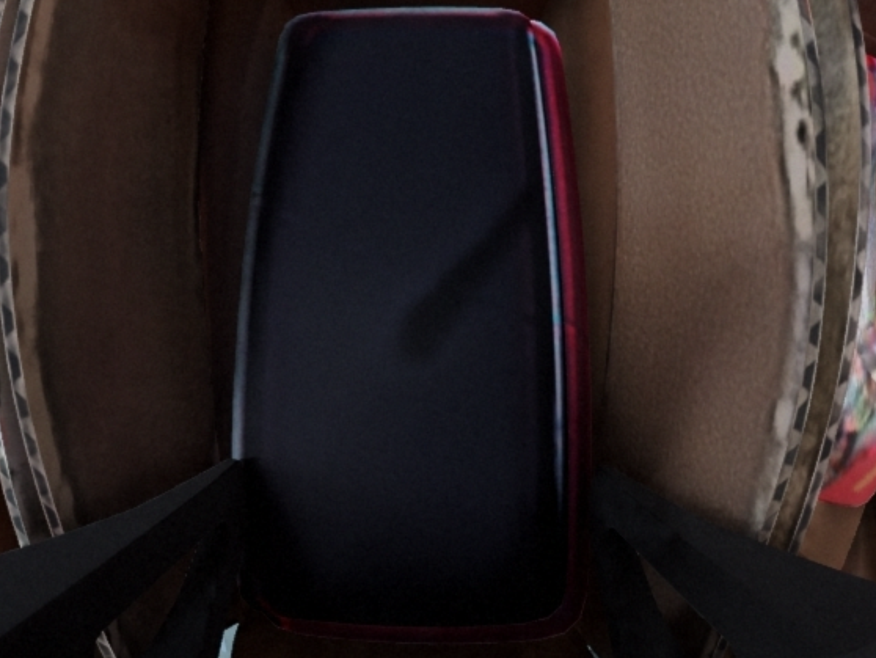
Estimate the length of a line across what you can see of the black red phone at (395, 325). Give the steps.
True size ≈ 8.3 cm
Edge pixels: (237, 325), (588, 325)
Size in pixels = 588 - 237 = 351 px
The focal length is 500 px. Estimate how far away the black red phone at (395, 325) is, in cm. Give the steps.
Distance = focal length × true size / size in pixels = 500 × 8.3 / 351 = 11.8 cm
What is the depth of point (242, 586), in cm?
9.4
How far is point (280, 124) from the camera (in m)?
0.127
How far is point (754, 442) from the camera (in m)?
0.067
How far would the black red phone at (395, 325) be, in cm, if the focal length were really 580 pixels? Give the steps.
Distance = focal length × true size / size in pixels = 580 × 8.3 / 351 = 13.7 cm
